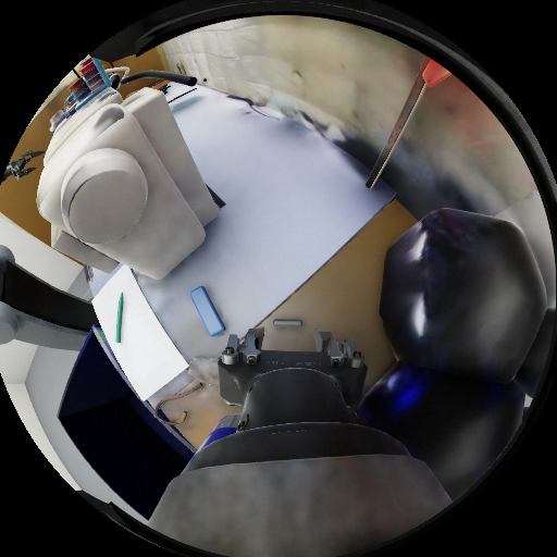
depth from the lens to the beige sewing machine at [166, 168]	15.9 cm
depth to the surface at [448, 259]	15.8 cm
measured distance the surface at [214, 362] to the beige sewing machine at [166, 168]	23.2 cm
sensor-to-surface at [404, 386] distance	16.4 cm
